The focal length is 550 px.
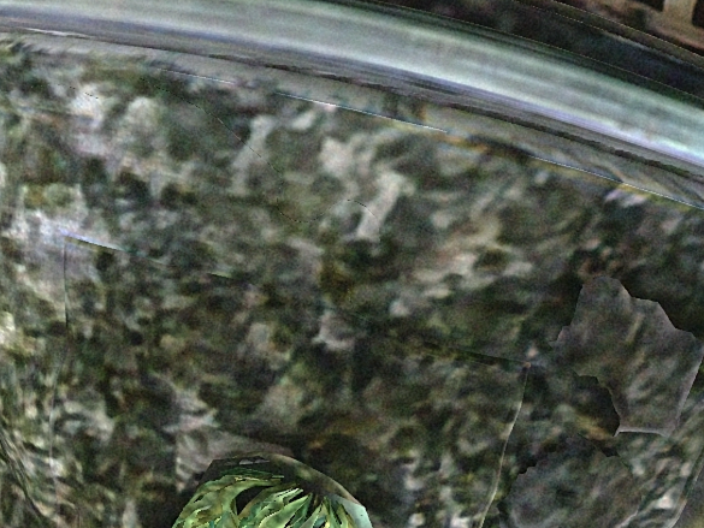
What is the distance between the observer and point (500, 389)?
0.483ft

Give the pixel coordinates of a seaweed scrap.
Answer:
(595, 478)

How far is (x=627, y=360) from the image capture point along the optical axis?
0.425ft

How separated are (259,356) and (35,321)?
0.282ft

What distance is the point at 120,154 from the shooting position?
0.15m

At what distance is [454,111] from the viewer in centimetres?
12.8

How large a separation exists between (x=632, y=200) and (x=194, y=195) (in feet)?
0.38

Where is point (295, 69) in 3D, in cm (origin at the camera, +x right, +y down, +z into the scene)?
(-1.4, -4.8, 12.9)

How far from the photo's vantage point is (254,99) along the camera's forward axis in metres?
0.13

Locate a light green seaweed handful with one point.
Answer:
(248, 506)

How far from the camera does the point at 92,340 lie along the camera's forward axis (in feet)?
0.55

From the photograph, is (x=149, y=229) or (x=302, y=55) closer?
(x=302, y=55)

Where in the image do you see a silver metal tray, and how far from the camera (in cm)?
(60, 0), 10.3 cm

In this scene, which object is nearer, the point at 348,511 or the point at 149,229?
the point at 348,511

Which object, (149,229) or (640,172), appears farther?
(149,229)

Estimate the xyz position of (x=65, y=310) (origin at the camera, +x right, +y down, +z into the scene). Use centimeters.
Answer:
(-9.6, 1.6, 16.8)

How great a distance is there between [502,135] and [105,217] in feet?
0.37

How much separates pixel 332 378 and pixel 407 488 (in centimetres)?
3.9

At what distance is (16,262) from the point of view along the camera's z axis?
163 millimetres

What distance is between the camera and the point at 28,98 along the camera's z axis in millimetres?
140
